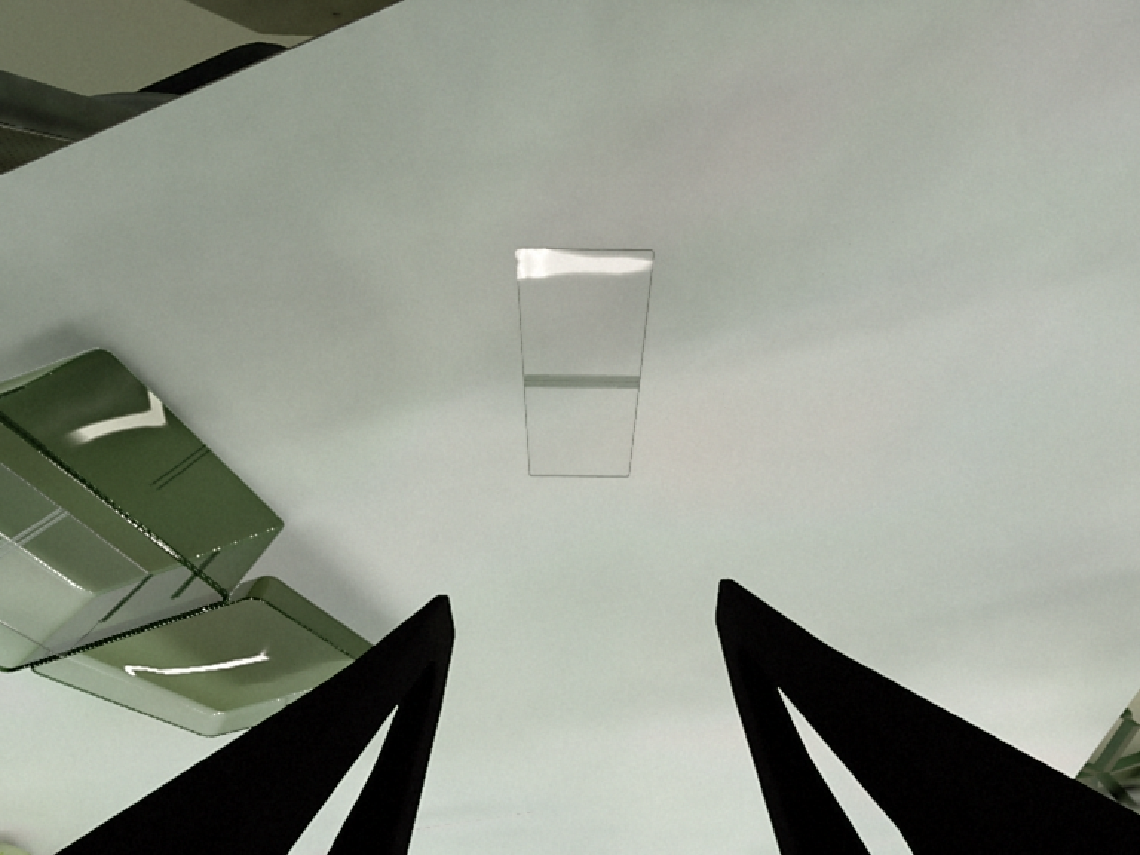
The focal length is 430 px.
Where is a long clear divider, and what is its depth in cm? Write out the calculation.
Location: (585, 364)
Edges: (522, 362), (642, 362)
Size in pixels = 642 - 522 = 120 px
True size: about 5.1 cm
Depth = focal length * true size / size in pixels = 430 * 5.1 / 120 = 18.3 cm
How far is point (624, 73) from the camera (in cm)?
13.5
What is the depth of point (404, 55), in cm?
13.3
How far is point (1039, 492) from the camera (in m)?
0.219
